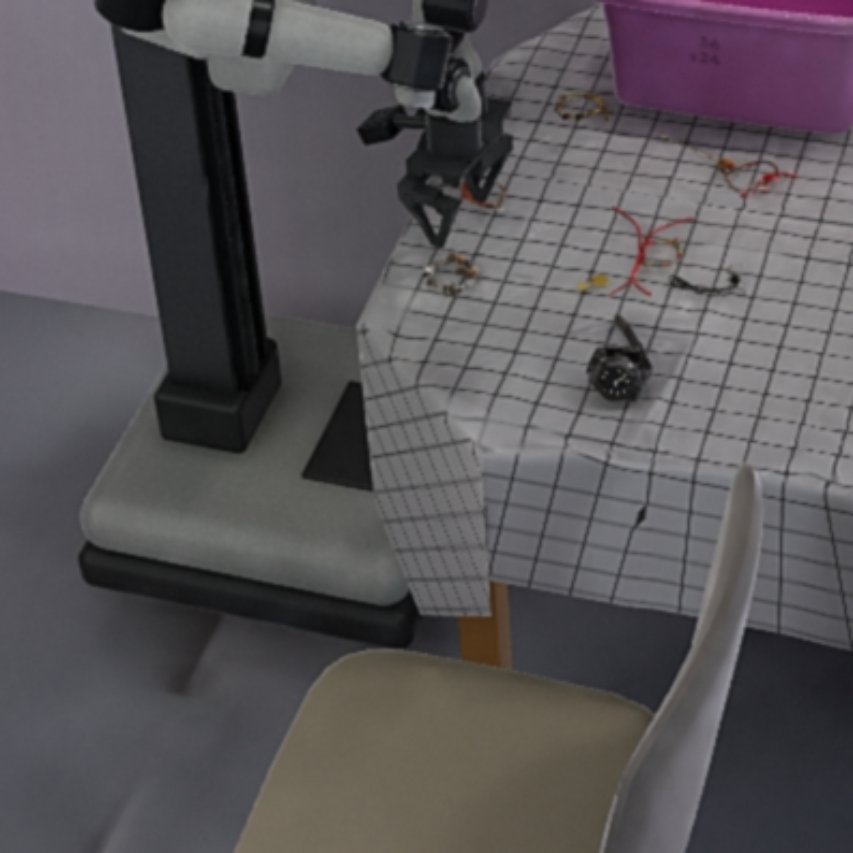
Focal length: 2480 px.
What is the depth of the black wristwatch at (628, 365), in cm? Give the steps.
Physical size ≈ 6.5 cm
Endpoints: (597, 348), (650, 377)
Size in the image = sqrt((650 - 597)^2 + (377 - 348)^2) = 60 px
Distance = focal length * physical size / size in the image = 2480 * 6.5 / 60 = 268.7 cm
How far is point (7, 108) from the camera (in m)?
3.803
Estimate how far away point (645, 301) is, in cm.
279.2
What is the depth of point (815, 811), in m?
3.113
